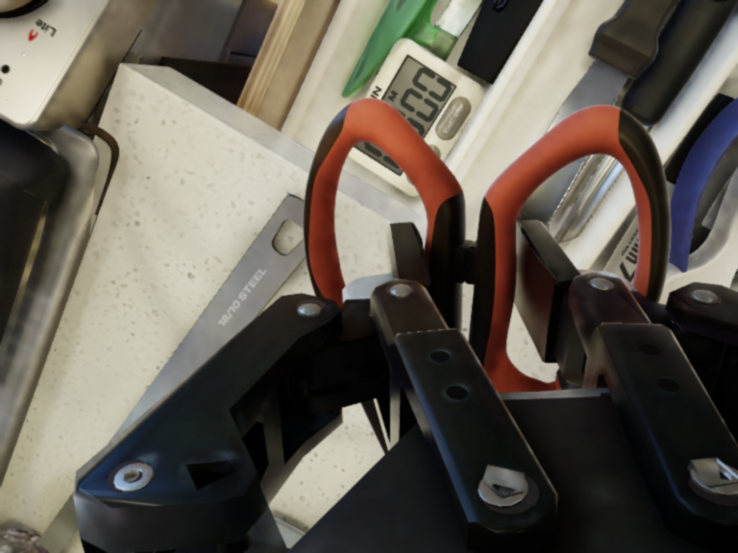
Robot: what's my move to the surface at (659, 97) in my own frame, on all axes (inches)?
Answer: 5.4 right, 0.3 up, 7.2 forward
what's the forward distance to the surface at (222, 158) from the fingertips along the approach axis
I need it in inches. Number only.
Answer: 4.1
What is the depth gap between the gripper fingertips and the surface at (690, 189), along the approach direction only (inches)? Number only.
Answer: 6.1
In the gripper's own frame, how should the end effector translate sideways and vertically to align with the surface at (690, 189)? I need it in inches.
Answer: 5.9 right, 1.4 down
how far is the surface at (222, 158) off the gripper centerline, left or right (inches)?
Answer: 3.3 left
